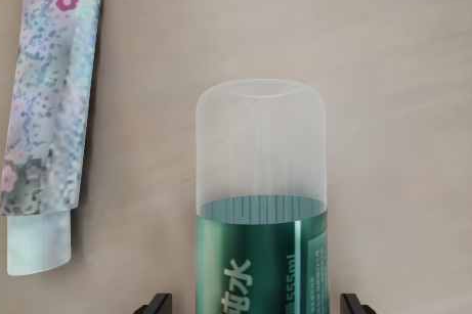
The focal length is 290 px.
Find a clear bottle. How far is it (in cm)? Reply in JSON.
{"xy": [285, 191], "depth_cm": 11.6}
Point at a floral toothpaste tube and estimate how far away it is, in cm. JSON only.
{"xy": [61, 116], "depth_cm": 15.7}
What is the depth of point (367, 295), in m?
0.174
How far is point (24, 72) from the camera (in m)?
0.160
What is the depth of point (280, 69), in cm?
18.2
